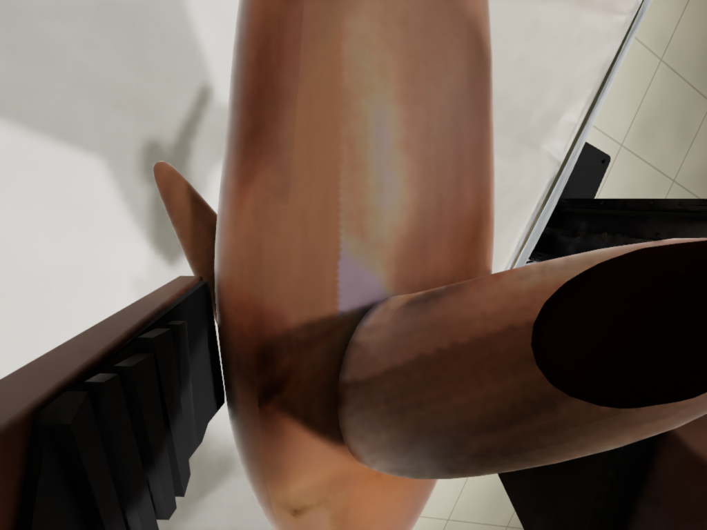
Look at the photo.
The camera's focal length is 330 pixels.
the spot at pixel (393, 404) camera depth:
2.7 cm
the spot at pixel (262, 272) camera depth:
4.4 cm
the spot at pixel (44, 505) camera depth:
2.9 cm
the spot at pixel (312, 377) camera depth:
4.4 cm
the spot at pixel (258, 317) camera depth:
4.5 cm
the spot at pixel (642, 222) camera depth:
56.5 cm
